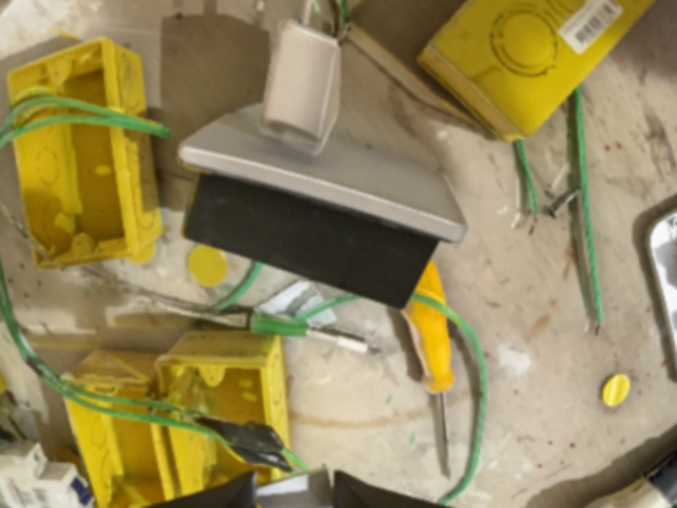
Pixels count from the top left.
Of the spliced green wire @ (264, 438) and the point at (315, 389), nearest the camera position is the spliced green wire @ (264, 438).
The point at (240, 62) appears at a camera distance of 0.242 m.
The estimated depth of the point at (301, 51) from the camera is 0.179 m.
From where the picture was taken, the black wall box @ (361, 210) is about 0.180 m away.
